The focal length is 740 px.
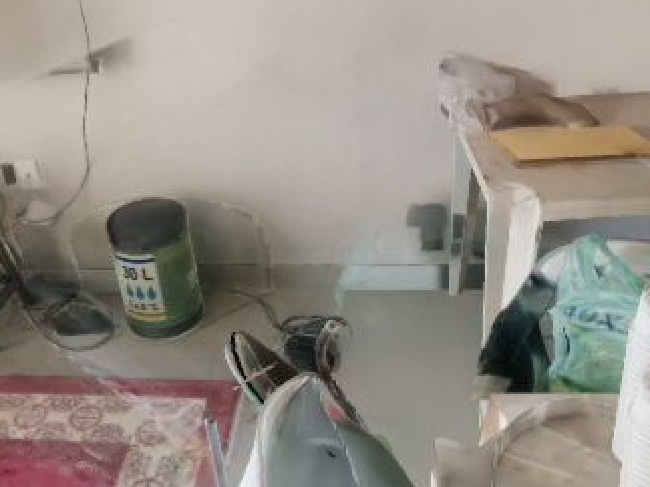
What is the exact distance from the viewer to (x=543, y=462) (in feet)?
3.822

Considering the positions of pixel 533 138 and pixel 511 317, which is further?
pixel 533 138

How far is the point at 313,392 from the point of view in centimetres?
108.3

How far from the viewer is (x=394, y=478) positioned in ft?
3.385

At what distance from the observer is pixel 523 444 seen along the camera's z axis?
119.6 cm

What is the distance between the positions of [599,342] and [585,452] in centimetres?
37.8

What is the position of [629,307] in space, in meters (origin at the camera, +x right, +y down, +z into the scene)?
(0.572, 0.119, 1.491)

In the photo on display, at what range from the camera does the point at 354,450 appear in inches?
40.98

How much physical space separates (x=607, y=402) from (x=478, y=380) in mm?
337

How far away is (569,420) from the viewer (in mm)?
1235

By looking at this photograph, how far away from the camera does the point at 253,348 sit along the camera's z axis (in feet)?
4.065

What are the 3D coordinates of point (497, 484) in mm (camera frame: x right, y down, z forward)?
(249, 351, 1133)

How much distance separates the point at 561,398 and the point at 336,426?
0.390 metres

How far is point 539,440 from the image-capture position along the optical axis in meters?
1.202

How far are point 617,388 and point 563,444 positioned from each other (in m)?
0.355

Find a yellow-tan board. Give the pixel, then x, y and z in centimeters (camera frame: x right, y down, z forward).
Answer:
(603,142), at (73.7, -27.4, 207.5)

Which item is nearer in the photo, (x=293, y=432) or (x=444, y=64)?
(x=293, y=432)

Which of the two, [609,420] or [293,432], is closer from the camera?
[293,432]
